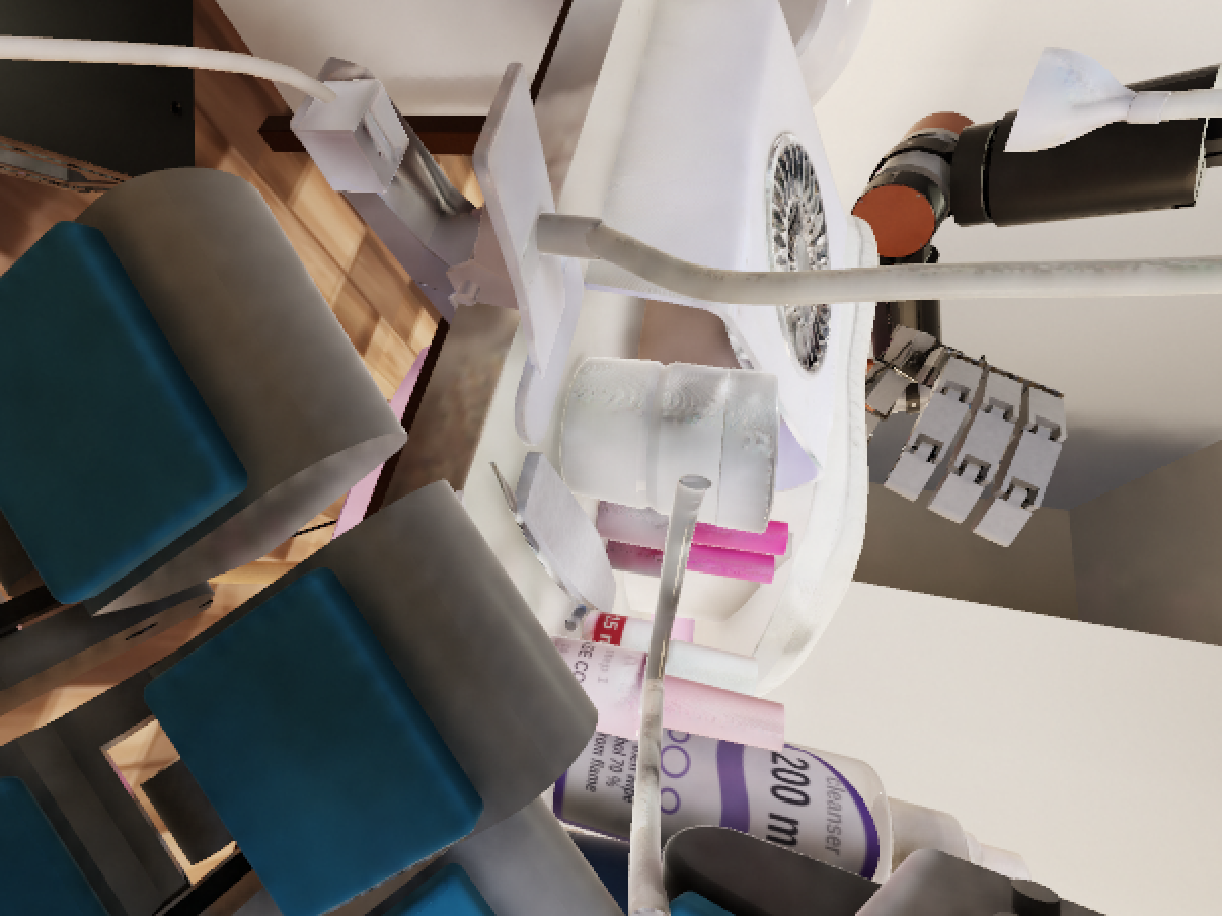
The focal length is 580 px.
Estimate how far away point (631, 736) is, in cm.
19.3
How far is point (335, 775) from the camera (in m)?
0.042
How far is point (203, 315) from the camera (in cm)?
4.1
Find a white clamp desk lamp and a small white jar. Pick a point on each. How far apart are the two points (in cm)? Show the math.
White clamp desk lamp: at (546, 284), depth ~ 14.2 cm
Small white jar: at (651, 430), depth ~ 18.2 cm
Offset in the image plane ~ 4.6 cm
Depth offset = 18.2 - 14.2 = 4.0 cm
Total distance = sqrt(offset in the image plane**2 + depth offset**2) = sqrt(4.6**2 + 4.0**2) = 6.1 cm
